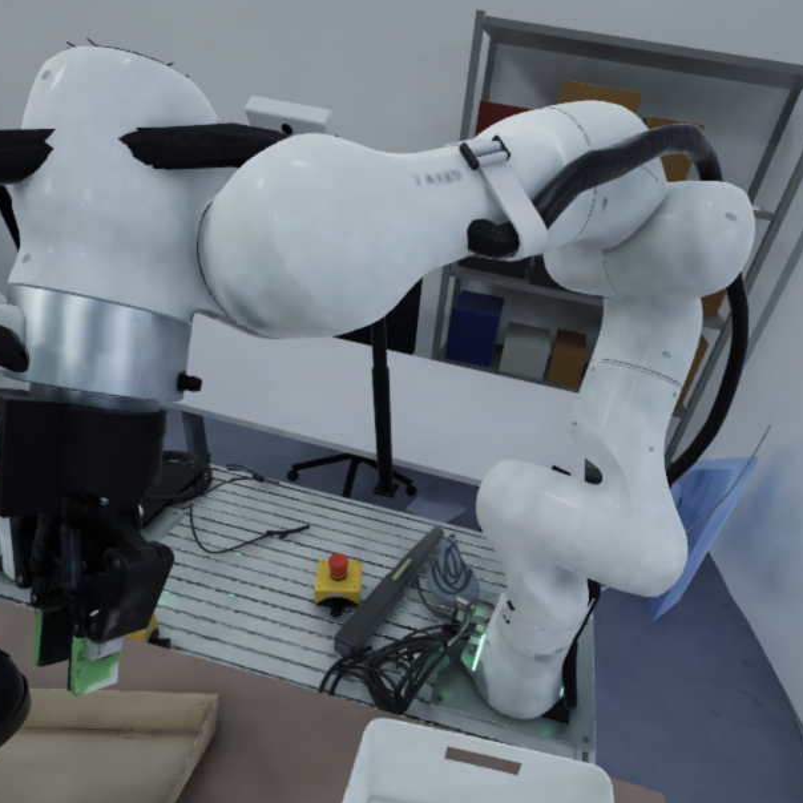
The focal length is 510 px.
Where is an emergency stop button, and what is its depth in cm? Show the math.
Pixel: (334, 573)
Opposite edges: (335, 616), (340, 553)
Apparent size = √((340 − 335)² + (616 − 553)²) = 63 px
Physical size ≈ 10.8 cm
Distance from the camera = focal length × physical size / apparent size = 510 × 10.8 / 63 = 87.4 cm
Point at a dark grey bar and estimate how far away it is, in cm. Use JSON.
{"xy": [351, 637], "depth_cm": 81.0}
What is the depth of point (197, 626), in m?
0.835
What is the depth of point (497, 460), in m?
1.226
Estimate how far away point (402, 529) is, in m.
1.083
